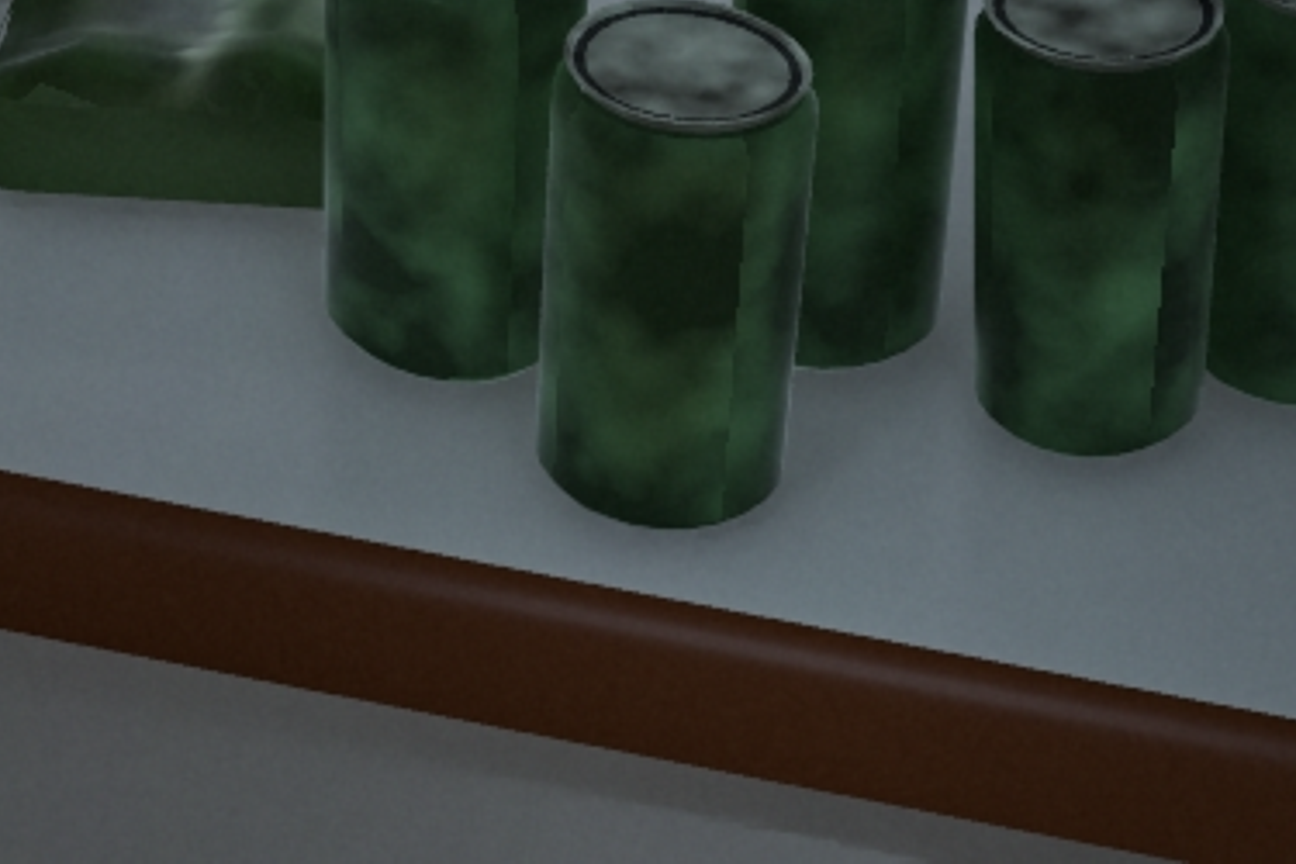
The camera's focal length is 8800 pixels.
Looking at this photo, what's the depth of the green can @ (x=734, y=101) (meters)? about 2.03 meters
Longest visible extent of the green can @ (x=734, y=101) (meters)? about 0.12 meters
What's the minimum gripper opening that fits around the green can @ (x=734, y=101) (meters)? about 0.06 meters
